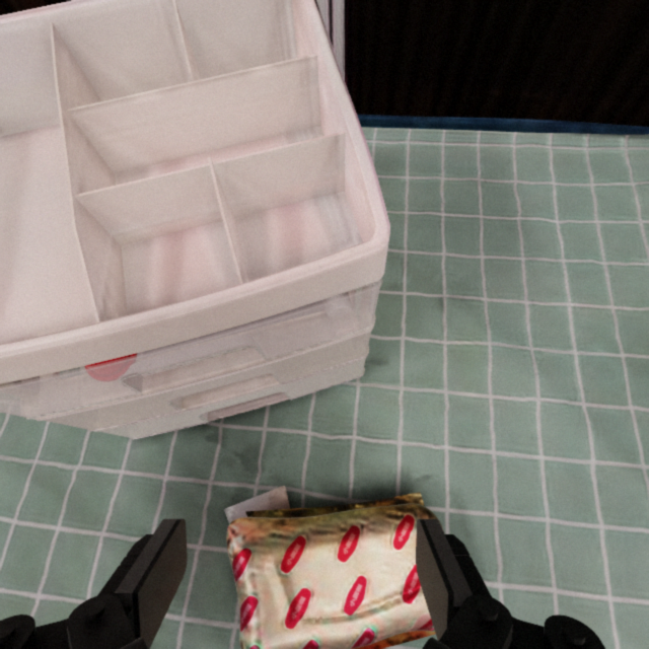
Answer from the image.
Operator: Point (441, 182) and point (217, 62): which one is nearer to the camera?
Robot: Point (217, 62) is in front.
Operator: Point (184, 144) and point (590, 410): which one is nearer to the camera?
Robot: Point (184, 144) is in front.
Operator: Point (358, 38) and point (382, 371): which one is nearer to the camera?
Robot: Point (382, 371) is in front.
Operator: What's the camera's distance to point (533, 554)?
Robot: Around 12.1 inches.
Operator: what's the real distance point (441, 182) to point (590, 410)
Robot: Straight line: 10.7 inches.
